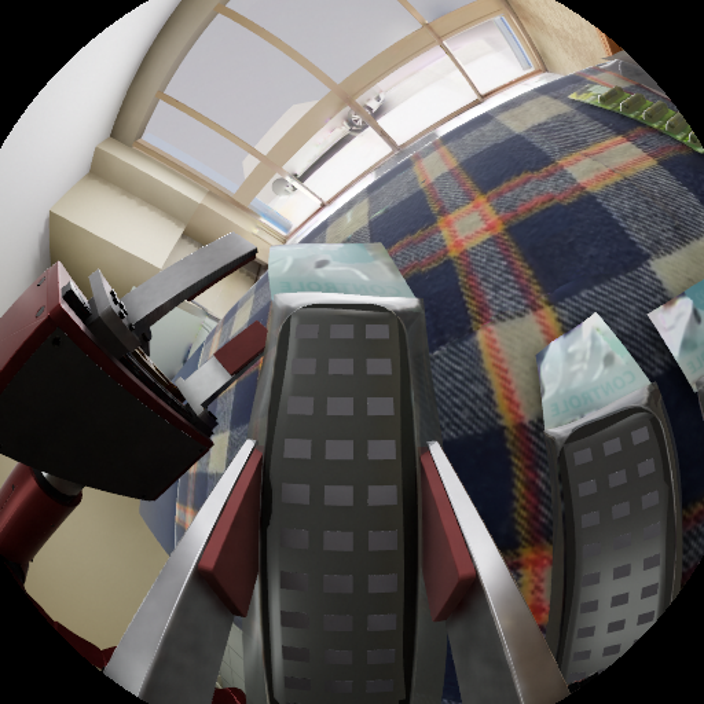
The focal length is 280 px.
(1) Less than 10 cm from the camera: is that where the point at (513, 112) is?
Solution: no
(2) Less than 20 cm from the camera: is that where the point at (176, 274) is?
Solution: yes
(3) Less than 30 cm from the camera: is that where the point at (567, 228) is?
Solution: yes
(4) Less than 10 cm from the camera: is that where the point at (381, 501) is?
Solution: yes
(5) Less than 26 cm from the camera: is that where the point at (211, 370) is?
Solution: yes
